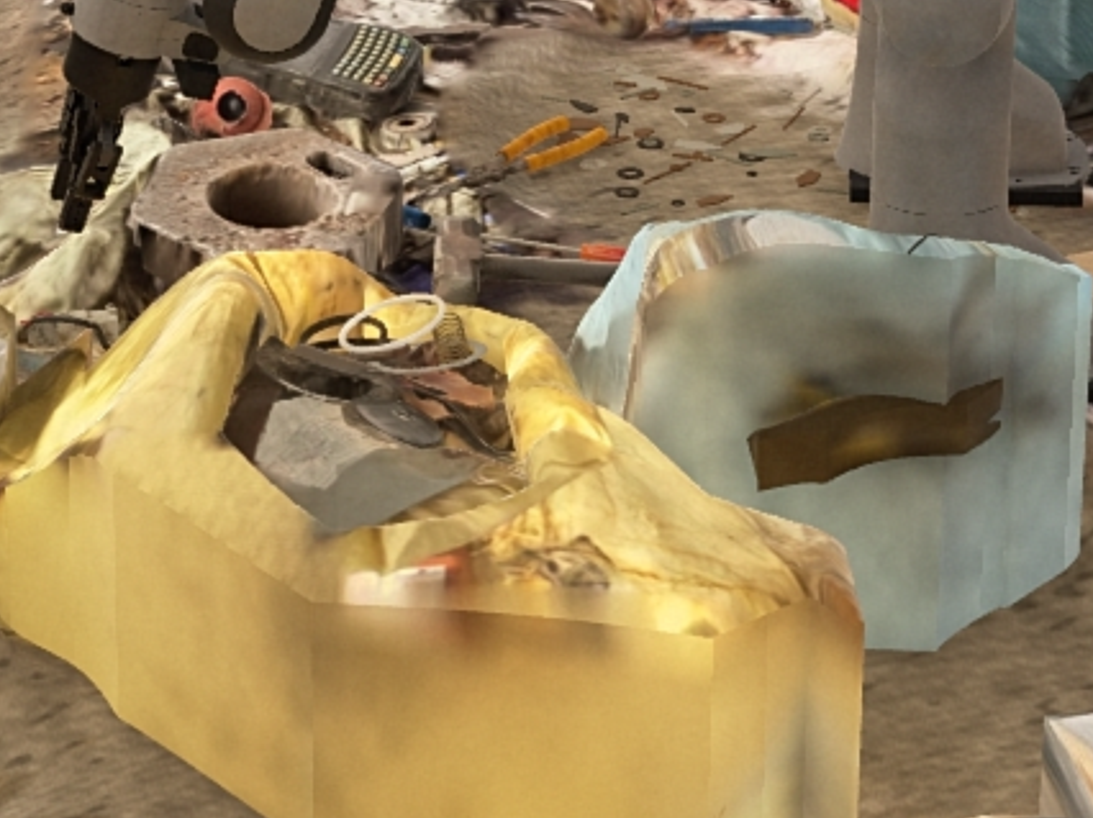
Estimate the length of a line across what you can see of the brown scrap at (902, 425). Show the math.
Actual span ≈ 18.8 cm
Edges: (752, 457), (1000, 405)
Apparent span = √((1000 - 752)² + (457 - 405)²) = 253 px
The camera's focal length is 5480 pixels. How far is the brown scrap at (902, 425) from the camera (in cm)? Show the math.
Depth = focal length · actual span / apparent span = 5480 · 18.8 / 253 = 407.2 cm
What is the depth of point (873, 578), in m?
3.949
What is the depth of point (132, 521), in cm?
381.1
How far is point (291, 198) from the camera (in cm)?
470.7
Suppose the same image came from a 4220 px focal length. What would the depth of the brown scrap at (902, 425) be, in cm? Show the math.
Depth = focal length · actual span / apparent span = 4220 · 18.8 / 253 = 313.6 cm
